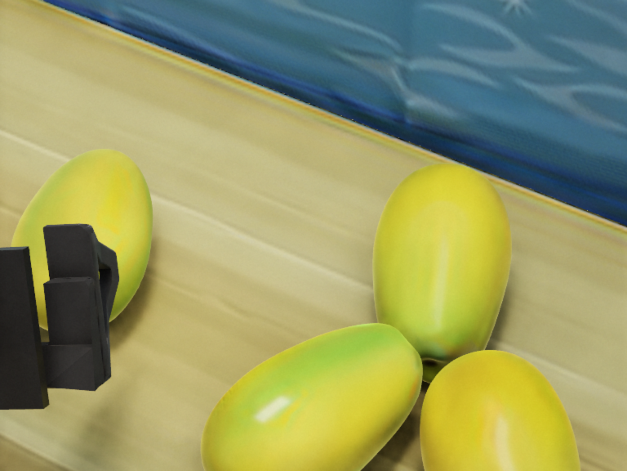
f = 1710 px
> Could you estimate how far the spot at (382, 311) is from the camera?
81.7 cm
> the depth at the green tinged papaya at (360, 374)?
76.0 cm
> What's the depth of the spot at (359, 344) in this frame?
77.2 cm
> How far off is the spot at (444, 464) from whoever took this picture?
73.7 cm
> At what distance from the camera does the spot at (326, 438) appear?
74.3 cm
